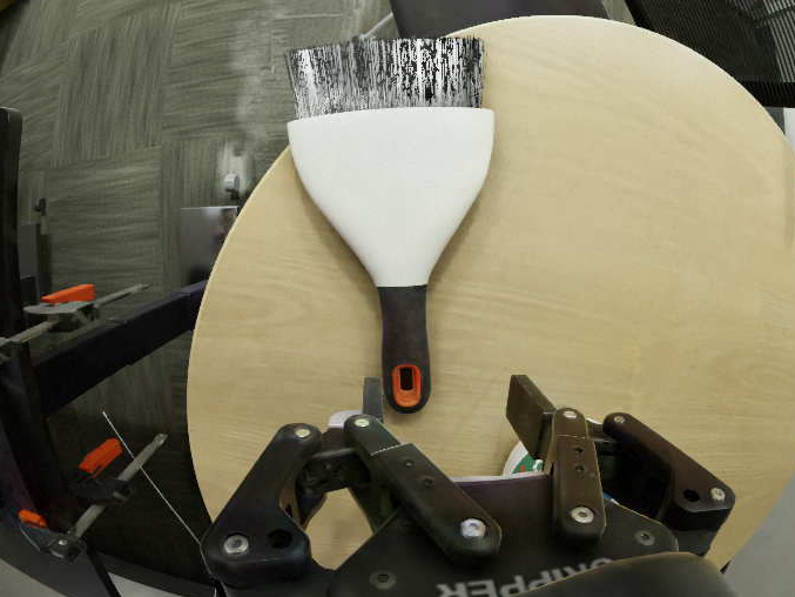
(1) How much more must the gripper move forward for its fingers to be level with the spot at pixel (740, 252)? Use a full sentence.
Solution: Moving straight along its axis, the tool tip reaches the level of the spot at pixel (740, 252) after 121 mm.
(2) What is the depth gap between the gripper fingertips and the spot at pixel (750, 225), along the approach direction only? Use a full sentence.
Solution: The forward offset of the spot at pixel (750, 225) from the gripper's fingertips along the tool axis is 121 mm.
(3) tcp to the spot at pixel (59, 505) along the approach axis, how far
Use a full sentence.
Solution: Moving straight along its axis, the tool tip reaches the level of the spot at pixel (59, 505) after 60 mm.
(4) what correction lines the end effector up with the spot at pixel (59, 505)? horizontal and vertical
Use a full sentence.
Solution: The end effector points straight at the spot at pixel (59, 505) after shifting 357 mm to the left and 170 mm down.
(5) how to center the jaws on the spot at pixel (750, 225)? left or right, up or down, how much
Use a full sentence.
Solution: For the TCP to aim directly at the spot at pixel (750, 225), the required in-plane correction is 364 mm to the right and 113 mm up.
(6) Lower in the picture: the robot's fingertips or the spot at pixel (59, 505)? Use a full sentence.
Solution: The spot at pixel (59, 505) is lower in the picture.
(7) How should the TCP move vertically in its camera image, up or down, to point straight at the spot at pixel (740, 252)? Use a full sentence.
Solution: As shown by the wrist cam, the gripper reaches the spot at pixel (740, 252) in aim by moving up.
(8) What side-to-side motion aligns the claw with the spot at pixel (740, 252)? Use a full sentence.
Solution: Lining my fingers up with the spot at pixel (740, 252) takes a sideways move of 347 mm to the right.
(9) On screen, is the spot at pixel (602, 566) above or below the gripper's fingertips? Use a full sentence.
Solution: In the photo, the spot at pixel (602, 566) is below the gripper's fingertips.
